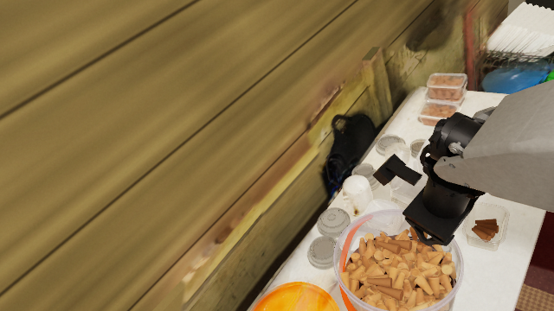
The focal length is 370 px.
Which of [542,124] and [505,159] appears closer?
[542,124]

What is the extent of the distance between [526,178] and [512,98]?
88 mm

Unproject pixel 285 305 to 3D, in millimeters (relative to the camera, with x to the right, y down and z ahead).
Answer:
(18, 322, 787)

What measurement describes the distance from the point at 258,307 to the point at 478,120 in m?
0.591

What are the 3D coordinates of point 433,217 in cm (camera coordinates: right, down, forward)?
(21.4, 8.5, 50.3)

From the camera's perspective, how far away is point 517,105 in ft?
1.141

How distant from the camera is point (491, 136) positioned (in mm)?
342

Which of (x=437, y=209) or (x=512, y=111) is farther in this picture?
(x=437, y=209)

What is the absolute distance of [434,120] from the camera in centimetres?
104.5

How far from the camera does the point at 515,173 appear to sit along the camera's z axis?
1.081 feet

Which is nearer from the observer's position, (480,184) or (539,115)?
(539,115)

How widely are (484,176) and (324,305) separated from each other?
0.503m

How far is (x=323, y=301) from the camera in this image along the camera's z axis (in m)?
0.769

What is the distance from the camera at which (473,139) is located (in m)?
0.365

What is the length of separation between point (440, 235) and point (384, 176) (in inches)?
4.36

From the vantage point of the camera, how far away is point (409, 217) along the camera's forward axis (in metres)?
0.509

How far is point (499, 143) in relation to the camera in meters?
0.323
